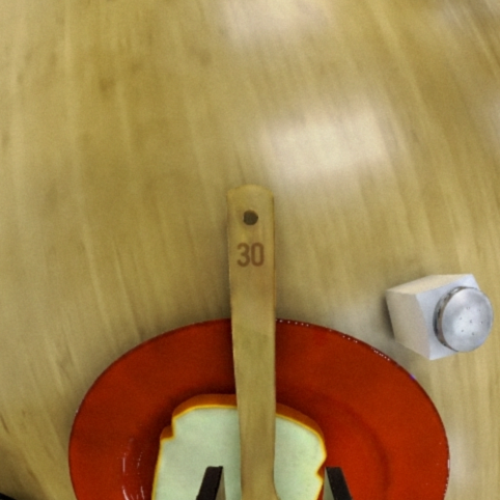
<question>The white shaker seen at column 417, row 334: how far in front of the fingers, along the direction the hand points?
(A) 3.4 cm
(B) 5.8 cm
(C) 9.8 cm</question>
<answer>(A) 3.4 cm</answer>
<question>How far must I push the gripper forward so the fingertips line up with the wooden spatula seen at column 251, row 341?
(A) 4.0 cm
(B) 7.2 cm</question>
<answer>(A) 4.0 cm</answer>
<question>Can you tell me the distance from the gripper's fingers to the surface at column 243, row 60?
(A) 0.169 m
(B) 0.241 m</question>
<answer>(B) 0.241 m</answer>
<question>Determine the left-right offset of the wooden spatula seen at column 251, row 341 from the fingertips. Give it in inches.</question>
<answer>Left: 0.4 in.</answer>
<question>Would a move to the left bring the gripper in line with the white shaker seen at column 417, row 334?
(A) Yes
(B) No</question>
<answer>(B) No</answer>
